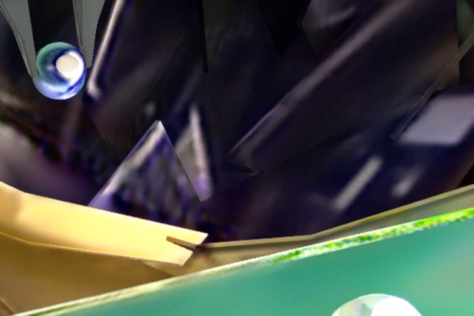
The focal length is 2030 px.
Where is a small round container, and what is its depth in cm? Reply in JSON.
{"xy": [57, 60], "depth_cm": 138.9}
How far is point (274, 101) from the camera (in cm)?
183.2
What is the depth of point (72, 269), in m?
1.530
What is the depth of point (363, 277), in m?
1.385
